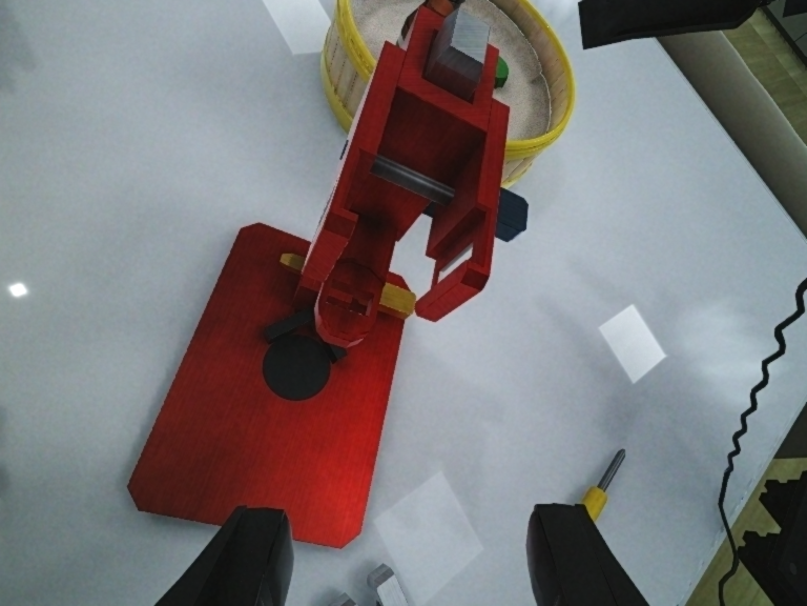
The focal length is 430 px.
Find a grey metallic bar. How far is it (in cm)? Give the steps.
Pixel: (459, 68)
Edge pixels: (443, 89), (478, 19)
Size in pixels = sqrt((478 - 443)^2 + (89 - 19)^2) = 78 px
Physical size: about 2.2 cm
Depth = focal length * physical size / size in pixels = 430 * 2.2 / 78 = 12.1 cm
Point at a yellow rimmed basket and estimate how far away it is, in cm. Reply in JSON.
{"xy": [559, 112], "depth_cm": 38.2}
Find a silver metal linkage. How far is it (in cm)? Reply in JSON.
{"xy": [384, 576], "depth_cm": 23.1}
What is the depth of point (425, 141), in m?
0.133
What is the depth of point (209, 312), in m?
0.250
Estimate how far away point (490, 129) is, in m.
0.126
